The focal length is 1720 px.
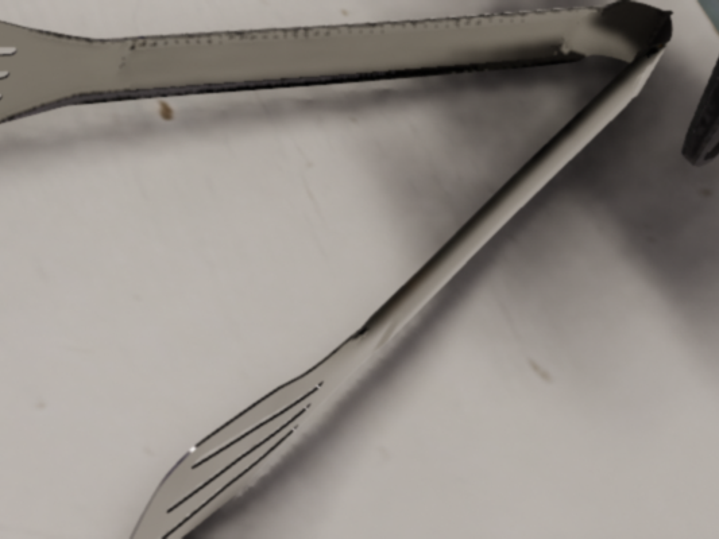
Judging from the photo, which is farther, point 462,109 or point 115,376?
point 462,109

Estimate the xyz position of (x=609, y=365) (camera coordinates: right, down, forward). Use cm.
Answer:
(6.5, 2.5, 44.9)

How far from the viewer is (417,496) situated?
15.69 inches

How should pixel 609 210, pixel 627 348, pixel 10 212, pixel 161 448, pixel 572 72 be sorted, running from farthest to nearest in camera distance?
pixel 572 72
pixel 609 210
pixel 627 348
pixel 10 212
pixel 161 448

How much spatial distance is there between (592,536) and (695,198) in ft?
0.456

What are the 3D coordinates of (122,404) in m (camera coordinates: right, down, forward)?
(-0.053, 0.030, 0.388)

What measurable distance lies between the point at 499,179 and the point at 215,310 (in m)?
0.107

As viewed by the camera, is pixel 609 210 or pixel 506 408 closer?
pixel 506 408

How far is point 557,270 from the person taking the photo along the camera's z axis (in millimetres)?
468

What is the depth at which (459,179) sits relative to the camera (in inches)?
18.86

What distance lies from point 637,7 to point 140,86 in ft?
0.552

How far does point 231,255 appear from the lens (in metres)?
0.430

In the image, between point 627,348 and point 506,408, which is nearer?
point 506,408

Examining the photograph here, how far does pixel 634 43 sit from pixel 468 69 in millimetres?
64

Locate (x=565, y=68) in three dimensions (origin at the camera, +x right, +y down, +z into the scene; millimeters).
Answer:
(64, -62, 532)

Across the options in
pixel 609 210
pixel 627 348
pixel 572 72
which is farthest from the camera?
pixel 572 72

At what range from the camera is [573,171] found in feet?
1.636

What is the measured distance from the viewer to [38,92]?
1.397ft

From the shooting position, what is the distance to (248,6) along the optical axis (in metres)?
0.499

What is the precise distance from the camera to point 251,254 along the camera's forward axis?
43.3cm

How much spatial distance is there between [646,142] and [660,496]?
13.5 cm

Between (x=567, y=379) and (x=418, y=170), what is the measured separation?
2.97 inches

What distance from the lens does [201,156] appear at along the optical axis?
0.450 m
